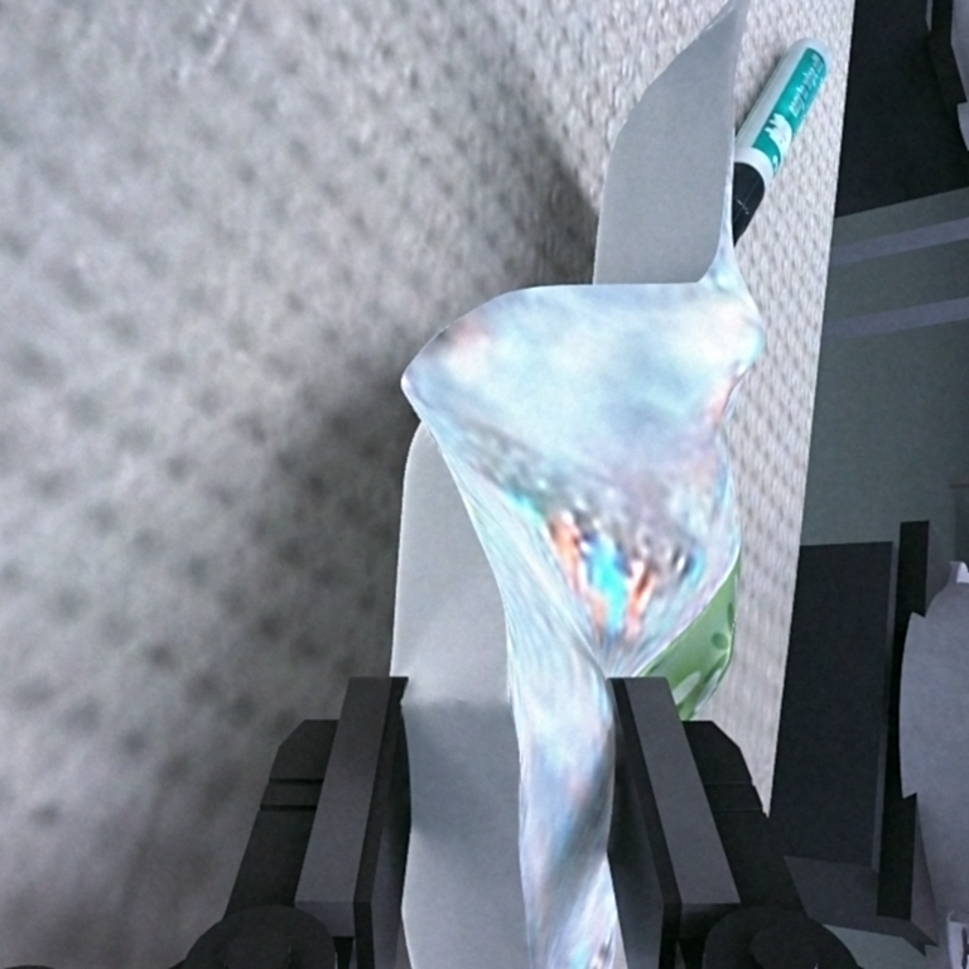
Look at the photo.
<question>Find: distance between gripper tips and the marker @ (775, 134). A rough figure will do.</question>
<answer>25 cm in a straight line.</answer>
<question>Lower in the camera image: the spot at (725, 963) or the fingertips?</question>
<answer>In the camera image, the spot at (725, 963) appears lower than the fingertips.</answer>
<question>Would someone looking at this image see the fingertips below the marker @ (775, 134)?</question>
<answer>Yes.</answer>
